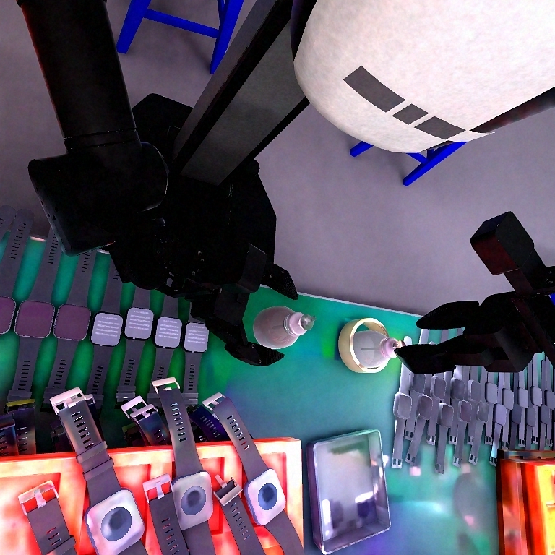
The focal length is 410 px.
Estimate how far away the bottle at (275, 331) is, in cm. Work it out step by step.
Real span ≈ 6.5 cm
Edges: (271, 307), (278, 348)
Span in the image = √((278 − 271)² + (348 − 307)²) = 42 px
Depth = focal length × real span / span in the image = 410 × 6.5 / 42 = 63.5 cm
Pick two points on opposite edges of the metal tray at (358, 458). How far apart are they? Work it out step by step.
Real span ≈ 16.5 cm
Edges: (341, 435), (353, 544)
Span in the image = √((353 − 341)² + (544 − 435)²) = 110 px
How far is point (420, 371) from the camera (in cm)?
51.0
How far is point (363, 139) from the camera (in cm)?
43.3
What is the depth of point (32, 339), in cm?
49.1
